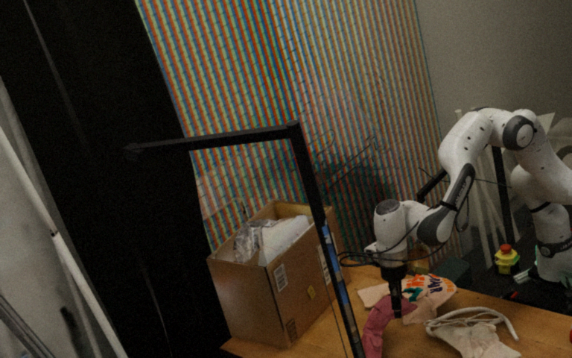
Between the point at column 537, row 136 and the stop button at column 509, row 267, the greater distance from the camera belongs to the stop button at column 509, row 267.
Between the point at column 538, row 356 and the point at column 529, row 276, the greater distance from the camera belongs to the point at column 529, row 276.
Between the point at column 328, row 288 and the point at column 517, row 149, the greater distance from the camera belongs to the point at column 328, row 288.
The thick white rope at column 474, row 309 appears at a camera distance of 2.38m.
